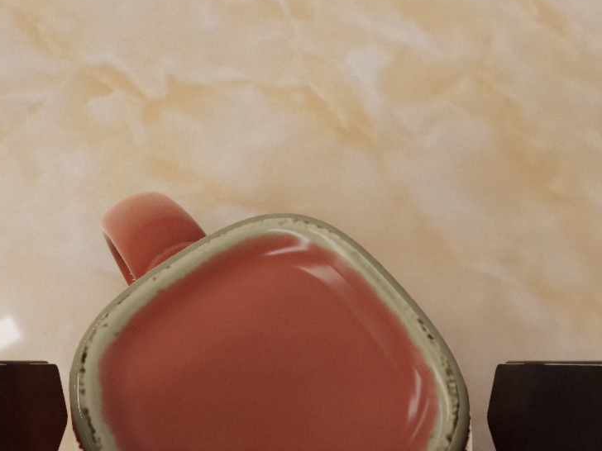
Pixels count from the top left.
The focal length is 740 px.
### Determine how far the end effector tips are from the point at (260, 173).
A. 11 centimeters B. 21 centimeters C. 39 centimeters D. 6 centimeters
A. 11 centimeters

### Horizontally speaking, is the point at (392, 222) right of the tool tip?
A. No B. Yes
B. Yes

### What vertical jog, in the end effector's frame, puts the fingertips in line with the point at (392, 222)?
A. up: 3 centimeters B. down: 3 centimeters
B. down: 3 centimeters

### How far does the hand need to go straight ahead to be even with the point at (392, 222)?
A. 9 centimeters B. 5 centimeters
A. 9 centimeters

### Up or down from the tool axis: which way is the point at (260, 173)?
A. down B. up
A. down

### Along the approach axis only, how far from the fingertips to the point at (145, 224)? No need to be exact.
2 centimeters

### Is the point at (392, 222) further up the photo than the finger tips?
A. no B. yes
B. yes

